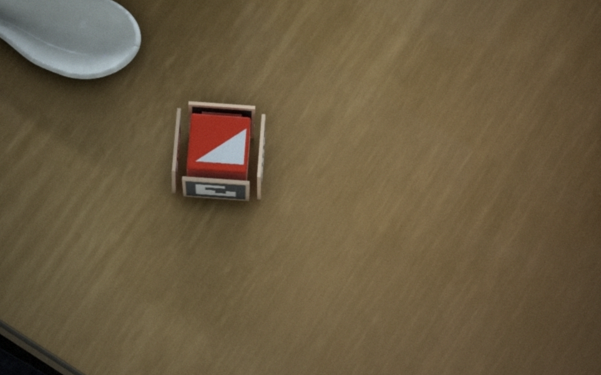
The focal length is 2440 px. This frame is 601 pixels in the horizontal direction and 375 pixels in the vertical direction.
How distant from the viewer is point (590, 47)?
3.508 feet

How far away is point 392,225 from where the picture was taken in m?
1.040

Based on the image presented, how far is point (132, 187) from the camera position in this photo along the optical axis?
3.417 ft

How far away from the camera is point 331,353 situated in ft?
3.348

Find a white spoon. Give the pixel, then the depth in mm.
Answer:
(59, 23), 1060 mm

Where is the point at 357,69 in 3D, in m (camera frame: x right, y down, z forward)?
(0.025, -0.052, 1.062)

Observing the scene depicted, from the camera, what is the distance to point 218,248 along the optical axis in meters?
1.034

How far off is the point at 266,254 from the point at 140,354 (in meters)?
0.069

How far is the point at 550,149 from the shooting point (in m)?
1.053

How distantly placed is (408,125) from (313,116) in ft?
0.135

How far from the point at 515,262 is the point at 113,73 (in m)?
0.192

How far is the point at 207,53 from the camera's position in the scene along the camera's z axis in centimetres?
106.3

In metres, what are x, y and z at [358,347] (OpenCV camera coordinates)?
(0.024, 0.067, 1.022)

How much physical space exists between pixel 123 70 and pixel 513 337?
0.205m

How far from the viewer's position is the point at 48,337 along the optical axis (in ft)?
3.343
